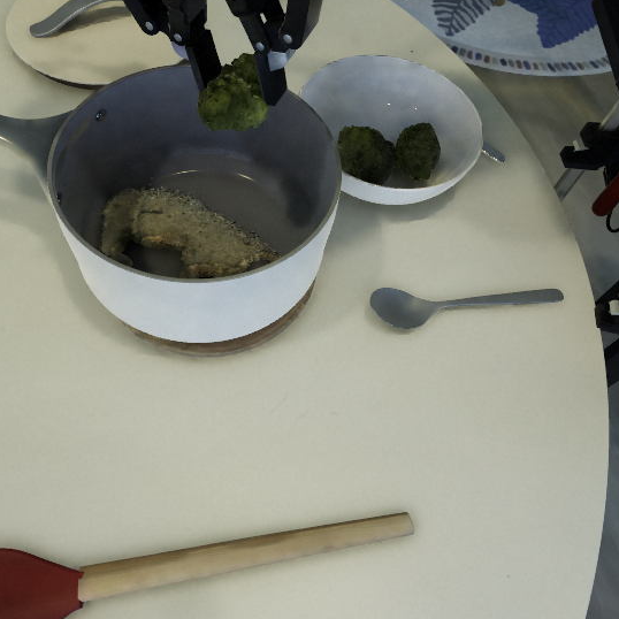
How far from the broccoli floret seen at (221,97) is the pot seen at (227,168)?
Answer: Around 183 mm
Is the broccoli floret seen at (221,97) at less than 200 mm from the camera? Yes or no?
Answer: No
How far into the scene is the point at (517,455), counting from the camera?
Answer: Around 449 mm
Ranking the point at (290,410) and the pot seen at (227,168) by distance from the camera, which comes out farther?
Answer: The pot seen at (227,168)
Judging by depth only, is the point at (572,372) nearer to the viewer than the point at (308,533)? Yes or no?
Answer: No
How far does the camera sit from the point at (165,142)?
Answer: Around 495 mm
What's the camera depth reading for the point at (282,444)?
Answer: Around 431 mm
